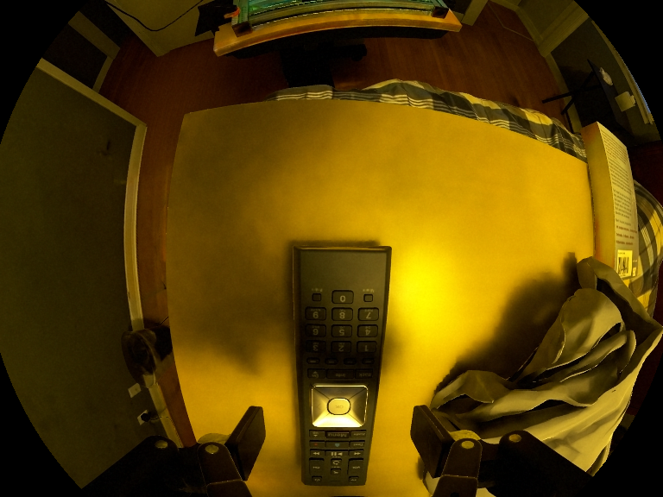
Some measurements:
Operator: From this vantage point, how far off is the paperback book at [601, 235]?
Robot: 132 millimetres
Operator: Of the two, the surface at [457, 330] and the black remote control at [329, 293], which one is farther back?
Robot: the surface at [457, 330]
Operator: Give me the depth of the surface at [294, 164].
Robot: 144 millimetres
